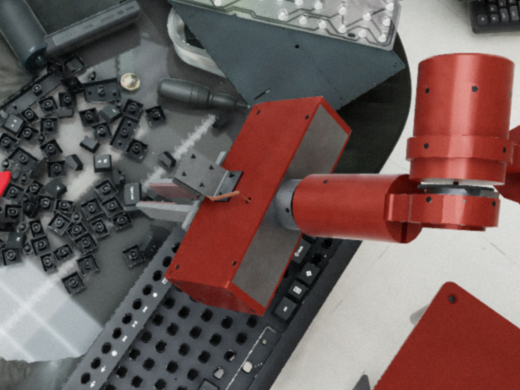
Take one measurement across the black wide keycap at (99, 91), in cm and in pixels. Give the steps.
Real size: about 3.7 cm
Opposite edges: (83, 94), (119, 88)
Size in pixels = sqrt((119 - 83)^2 + (94 - 88)^2) = 36 px
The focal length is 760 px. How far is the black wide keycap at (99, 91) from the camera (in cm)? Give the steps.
Distance = focal length * real size / size in pixels = 760 * 3.7 / 36 = 78.1 cm
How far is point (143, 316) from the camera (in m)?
0.700
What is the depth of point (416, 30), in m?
1.335
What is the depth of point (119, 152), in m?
0.764
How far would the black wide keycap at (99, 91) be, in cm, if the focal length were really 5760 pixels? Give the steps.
Distance = focal length * real size / size in pixels = 5760 * 3.7 / 36 = 592.0 cm
